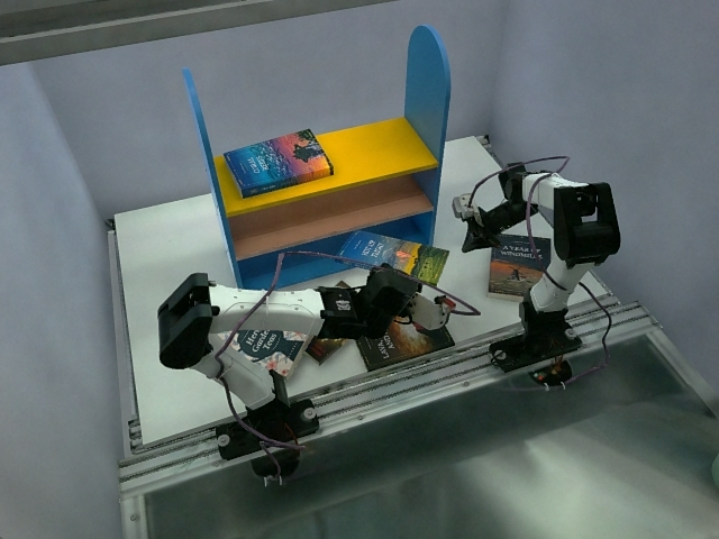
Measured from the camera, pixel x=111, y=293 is 1.54 metres away.
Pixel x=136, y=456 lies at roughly 1.18 metres from the camera.
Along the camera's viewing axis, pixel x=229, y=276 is 1.50 metres out.
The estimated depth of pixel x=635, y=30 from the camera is 1.22 metres.
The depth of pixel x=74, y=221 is 1.34 metres.
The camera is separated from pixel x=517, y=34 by 1.63 metres.
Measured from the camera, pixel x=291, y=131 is 1.68 metres away.
